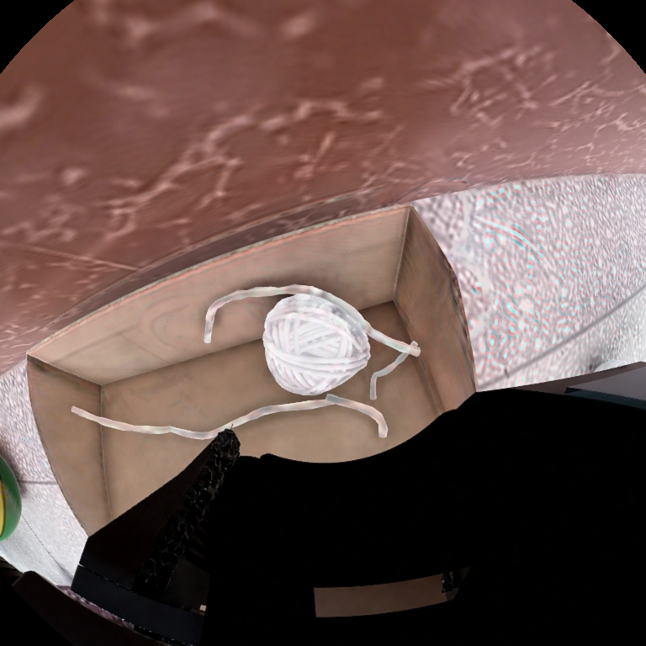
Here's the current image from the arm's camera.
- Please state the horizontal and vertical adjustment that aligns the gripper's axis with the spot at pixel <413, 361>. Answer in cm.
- Right by 6.6 cm and down by 3.3 cm
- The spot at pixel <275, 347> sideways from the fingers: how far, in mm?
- Left by 33 mm
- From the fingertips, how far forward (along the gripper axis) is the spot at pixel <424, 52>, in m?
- 0.022 m
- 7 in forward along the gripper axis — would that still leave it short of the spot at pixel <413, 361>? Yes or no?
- No
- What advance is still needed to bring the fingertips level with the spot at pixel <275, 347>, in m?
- 0.064 m
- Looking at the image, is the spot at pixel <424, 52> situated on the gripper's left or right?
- Right
